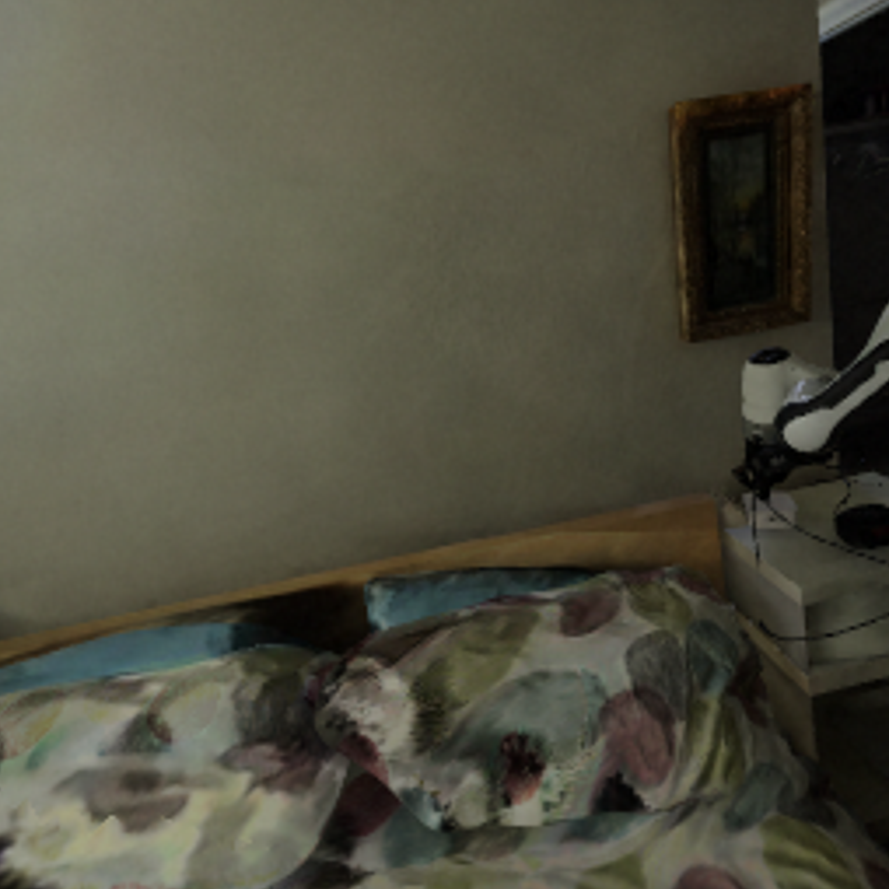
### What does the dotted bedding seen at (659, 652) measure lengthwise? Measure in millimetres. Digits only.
739

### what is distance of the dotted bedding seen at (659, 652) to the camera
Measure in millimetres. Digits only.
997

